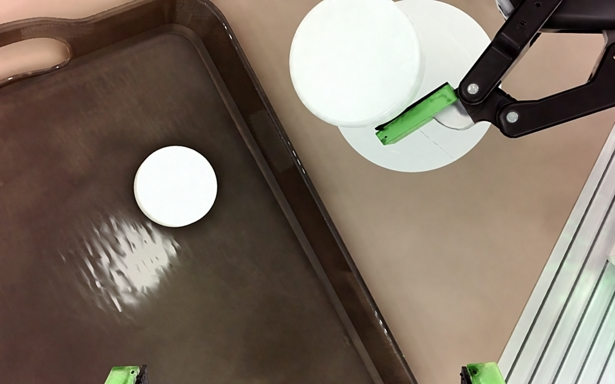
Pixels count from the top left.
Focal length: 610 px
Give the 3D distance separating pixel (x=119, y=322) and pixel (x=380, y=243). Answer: 20.3 cm
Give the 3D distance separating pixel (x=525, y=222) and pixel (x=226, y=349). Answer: 28.8 cm
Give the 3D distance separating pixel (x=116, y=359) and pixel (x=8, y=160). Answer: 14.2 cm
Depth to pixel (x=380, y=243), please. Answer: 48.3 cm
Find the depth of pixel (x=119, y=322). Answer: 39.4 cm
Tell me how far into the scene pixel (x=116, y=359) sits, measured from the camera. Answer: 39.1 cm
